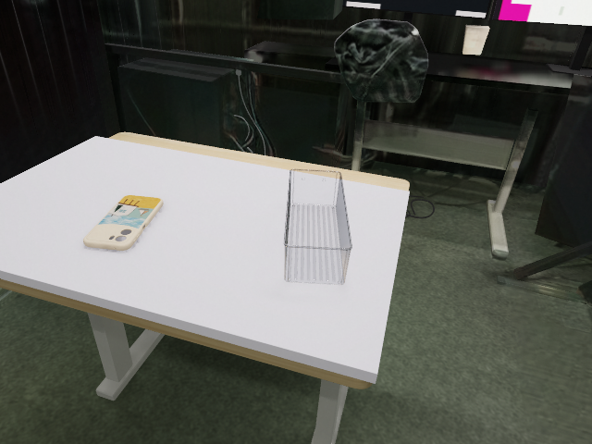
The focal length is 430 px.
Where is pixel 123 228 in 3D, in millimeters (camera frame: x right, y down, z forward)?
(-294, 12, 731)

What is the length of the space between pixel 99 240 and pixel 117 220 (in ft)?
0.204

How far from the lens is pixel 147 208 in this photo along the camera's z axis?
0.792 metres

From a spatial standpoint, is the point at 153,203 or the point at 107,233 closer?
the point at 107,233

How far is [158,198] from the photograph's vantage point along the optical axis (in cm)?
82.6

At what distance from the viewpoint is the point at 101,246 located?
69.7 centimetres

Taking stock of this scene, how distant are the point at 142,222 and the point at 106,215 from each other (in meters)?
0.073

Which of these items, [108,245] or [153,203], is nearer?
[108,245]

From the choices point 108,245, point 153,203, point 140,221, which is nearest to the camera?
point 108,245

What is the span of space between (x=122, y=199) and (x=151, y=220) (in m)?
0.090

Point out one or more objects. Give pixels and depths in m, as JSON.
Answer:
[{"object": "phone case", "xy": [126, 218], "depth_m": 0.760}, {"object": "clear plastic tray", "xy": [316, 229], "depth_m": 0.776}]

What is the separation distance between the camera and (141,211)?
0.783 metres

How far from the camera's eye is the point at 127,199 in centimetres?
81.7

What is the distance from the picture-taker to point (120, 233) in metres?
0.719

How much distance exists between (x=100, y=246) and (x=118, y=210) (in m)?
0.105

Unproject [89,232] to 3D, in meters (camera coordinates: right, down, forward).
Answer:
(-0.347, 0.018, 0.719)

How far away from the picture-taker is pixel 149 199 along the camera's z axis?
32.33 inches

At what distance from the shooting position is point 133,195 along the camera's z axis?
0.830 metres
